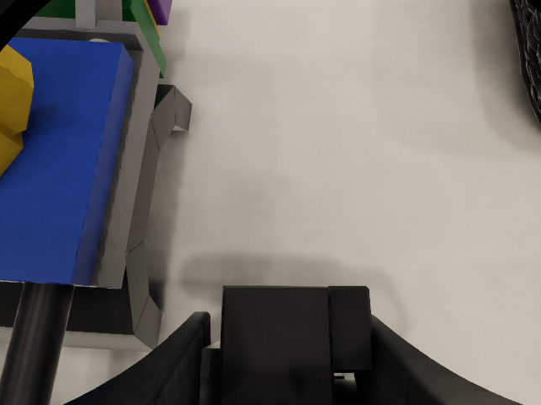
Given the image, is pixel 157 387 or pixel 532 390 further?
pixel 532 390

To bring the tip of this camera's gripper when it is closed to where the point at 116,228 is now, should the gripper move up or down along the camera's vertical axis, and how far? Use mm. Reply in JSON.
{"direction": "up", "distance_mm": 37}

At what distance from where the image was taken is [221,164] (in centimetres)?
22.1

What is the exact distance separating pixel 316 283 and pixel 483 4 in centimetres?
23.5

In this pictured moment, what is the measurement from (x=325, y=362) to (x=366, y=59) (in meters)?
0.21

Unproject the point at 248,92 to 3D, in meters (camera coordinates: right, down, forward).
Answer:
(-0.014, -0.073, 0.235)

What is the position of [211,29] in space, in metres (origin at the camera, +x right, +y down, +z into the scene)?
(-0.041, -0.122, 0.249)

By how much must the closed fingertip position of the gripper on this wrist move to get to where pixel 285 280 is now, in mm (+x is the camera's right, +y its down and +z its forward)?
(3, -3, 76)

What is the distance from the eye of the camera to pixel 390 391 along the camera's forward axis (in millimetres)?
92

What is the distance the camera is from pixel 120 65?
5.29 inches

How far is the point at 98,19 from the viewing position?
143 mm

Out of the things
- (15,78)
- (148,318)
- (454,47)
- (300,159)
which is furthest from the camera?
(454,47)

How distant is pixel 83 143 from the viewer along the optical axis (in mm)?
123

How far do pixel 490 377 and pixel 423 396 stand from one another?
0.495ft

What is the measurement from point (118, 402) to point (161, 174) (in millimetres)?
165

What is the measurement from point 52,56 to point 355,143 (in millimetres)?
164

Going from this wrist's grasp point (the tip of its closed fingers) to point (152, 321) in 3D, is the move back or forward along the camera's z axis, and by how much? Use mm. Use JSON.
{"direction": "forward", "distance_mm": 56}

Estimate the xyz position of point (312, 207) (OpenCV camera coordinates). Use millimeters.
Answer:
(25, 3, 212)

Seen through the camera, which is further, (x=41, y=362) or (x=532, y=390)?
(x=532, y=390)

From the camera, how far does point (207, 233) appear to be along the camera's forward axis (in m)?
0.21

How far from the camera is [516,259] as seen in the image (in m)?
0.20

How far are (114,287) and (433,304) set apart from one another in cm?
16.4

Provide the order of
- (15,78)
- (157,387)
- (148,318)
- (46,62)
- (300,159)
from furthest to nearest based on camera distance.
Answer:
1. (300,159)
2. (148,318)
3. (46,62)
4. (15,78)
5. (157,387)

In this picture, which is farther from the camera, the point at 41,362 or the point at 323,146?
the point at 323,146

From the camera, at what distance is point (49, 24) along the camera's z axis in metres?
0.14

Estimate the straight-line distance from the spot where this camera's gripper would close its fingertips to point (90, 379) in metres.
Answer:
0.13

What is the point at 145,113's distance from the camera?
15.6 centimetres
